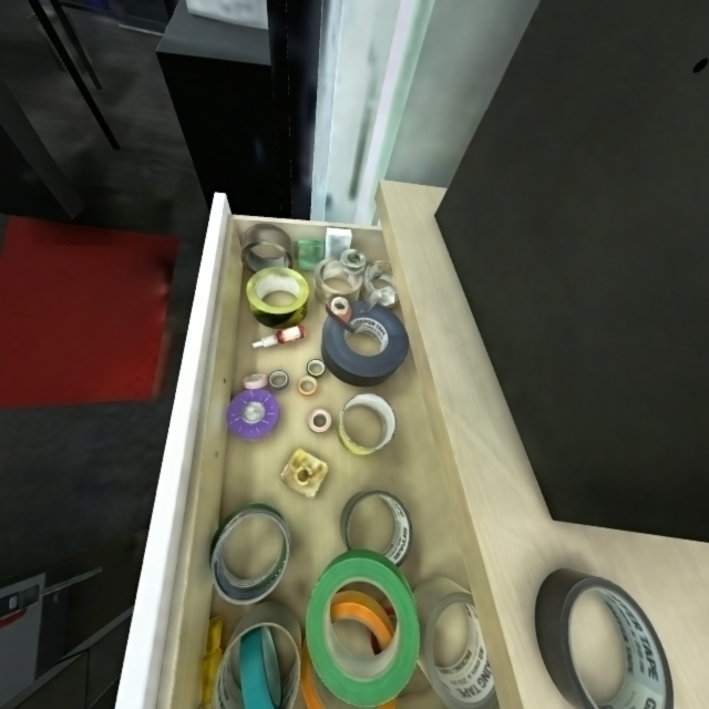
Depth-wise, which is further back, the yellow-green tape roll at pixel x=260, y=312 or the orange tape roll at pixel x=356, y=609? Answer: The farther one is the yellow-green tape roll.
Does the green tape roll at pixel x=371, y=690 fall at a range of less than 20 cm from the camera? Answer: No
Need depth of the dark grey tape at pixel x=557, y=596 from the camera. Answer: 20.8 cm or so.
